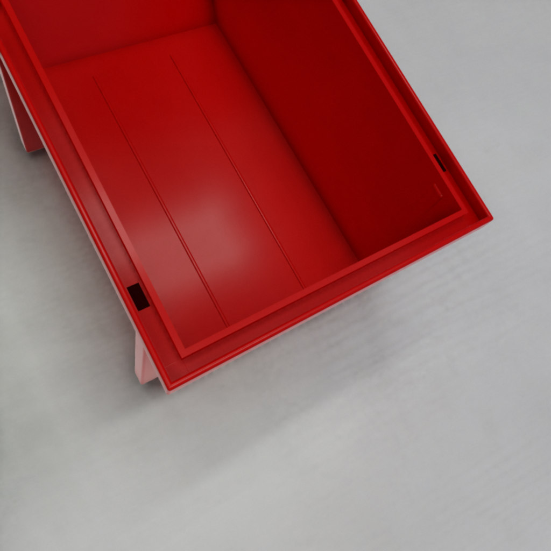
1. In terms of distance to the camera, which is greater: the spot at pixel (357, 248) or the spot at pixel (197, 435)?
The spot at pixel (357, 248).
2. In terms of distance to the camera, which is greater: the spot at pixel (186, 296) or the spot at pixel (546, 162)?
The spot at pixel (546, 162).
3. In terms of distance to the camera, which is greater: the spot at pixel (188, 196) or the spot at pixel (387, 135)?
The spot at pixel (188, 196).
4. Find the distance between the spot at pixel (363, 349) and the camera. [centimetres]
24.0 cm.
